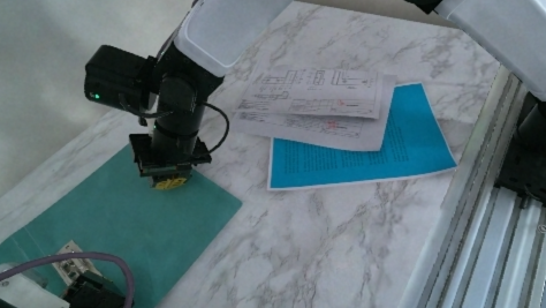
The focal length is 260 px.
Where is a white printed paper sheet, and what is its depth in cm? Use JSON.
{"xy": [280, 97], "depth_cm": 55.4}
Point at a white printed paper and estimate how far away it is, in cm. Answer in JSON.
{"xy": [320, 134], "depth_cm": 48.0}
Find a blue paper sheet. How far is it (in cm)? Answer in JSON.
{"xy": [411, 152], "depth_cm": 43.2}
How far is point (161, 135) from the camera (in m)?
0.356
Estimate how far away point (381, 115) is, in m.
0.481
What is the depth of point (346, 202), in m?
0.402
